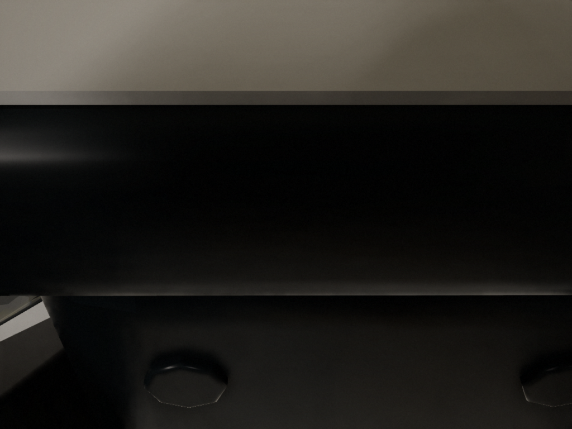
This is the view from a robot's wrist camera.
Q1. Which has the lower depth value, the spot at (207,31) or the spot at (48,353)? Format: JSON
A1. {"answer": "spot at (207,31)"}

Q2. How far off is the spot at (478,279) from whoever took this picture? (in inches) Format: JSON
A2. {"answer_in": 1.7}

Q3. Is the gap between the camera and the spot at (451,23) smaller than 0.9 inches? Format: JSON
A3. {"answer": false}

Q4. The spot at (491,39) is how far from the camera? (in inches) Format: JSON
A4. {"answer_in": 1.5}

